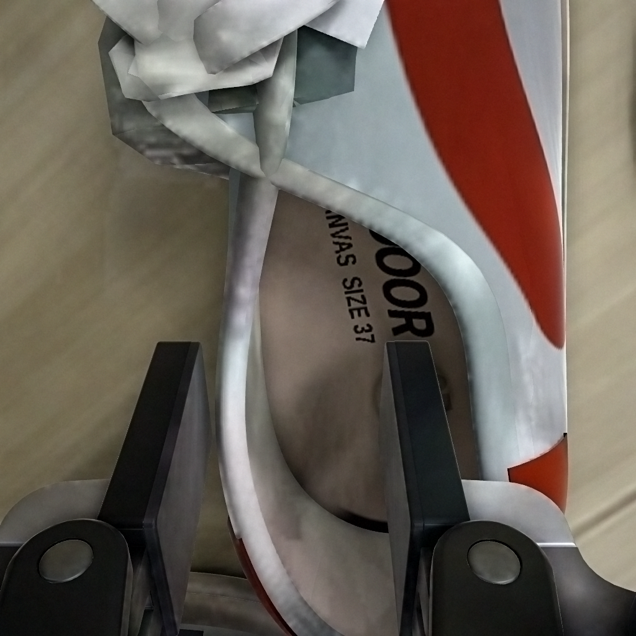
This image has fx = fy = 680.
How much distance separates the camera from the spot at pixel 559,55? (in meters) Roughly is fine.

The spot at pixel 559,55 sits about 0.13 m away.

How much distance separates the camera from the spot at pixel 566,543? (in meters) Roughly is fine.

The spot at pixel 566,543 sits about 0.08 m away.

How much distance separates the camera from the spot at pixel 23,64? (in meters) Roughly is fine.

The spot at pixel 23,64 sits about 0.16 m away.

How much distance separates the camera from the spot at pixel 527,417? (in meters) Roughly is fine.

The spot at pixel 527,417 sits about 0.11 m away.

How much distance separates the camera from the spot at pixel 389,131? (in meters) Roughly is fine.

The spot at pixel 389,131 sits about 0.10 m away.

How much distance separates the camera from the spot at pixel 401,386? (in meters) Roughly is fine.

The spot at pixel 401,386 sits about 0.09 m away.

